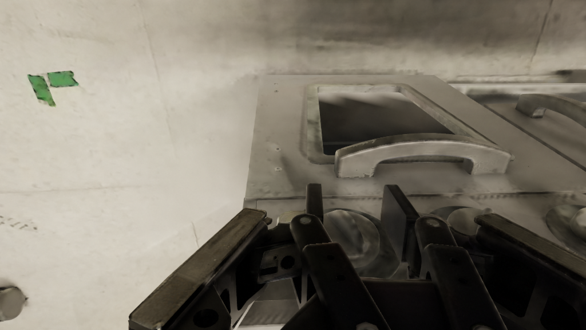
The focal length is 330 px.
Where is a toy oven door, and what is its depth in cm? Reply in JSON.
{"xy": [344, 115], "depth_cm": 35.5}
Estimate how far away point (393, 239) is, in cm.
15.1
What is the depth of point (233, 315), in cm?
10.7
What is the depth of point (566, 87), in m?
0.488
